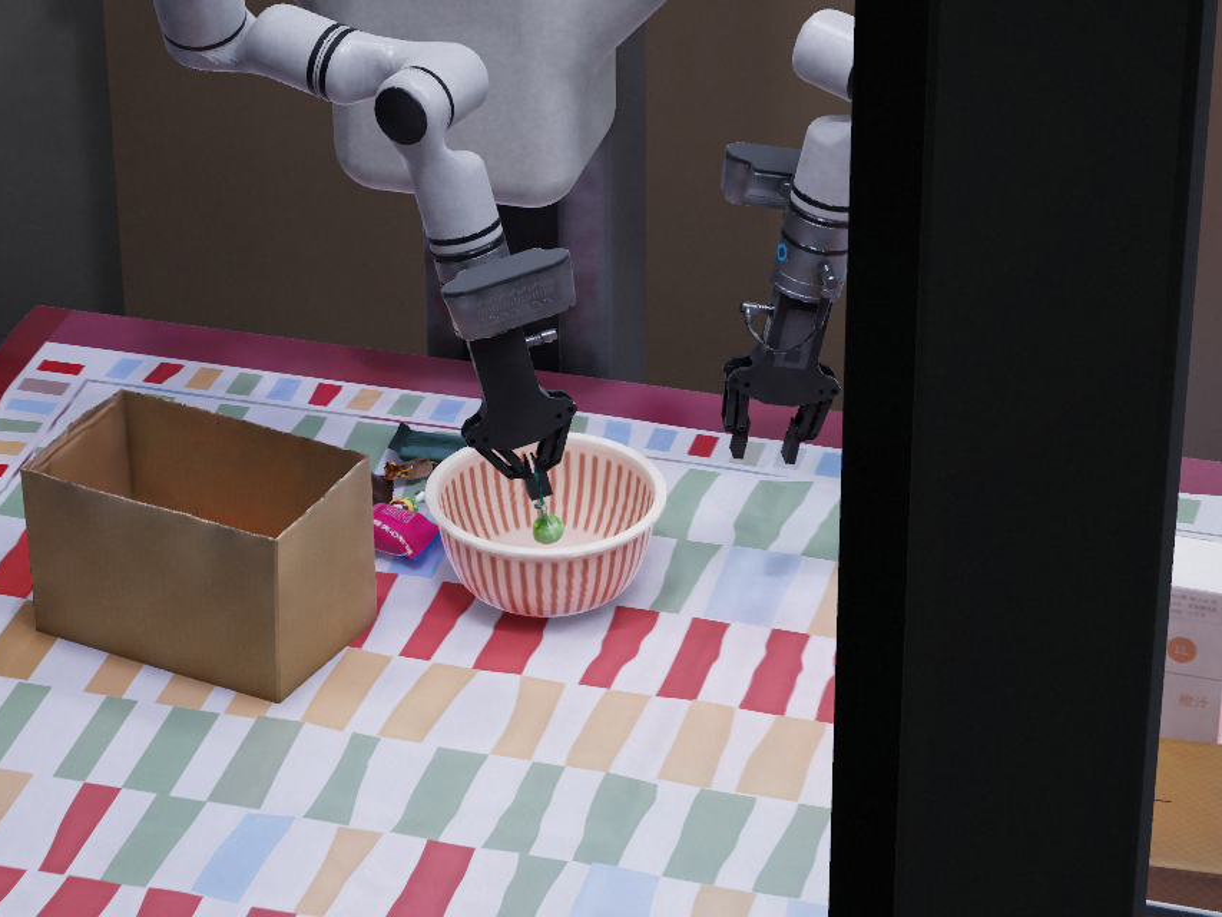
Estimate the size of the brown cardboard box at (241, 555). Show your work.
Physical span ≈ 28.6 cm
Edges: (23, 496), (376, 593)
Span in the image = sqrt((376 - 23)^2 + (593 - 496)^2) = 366 px
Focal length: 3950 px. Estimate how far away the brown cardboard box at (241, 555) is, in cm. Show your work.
Depth = focal length * physical span / span in the image = 3950 * 28.6 / 366 = 308.7 cm
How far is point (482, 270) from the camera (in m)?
2.948
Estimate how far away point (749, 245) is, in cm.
420.7
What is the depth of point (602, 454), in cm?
320.8
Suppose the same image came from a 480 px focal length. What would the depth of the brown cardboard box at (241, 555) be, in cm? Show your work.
Depth = focal length * physical span / span in the image = 480 * 28.6 / 366 = 37.5 cm
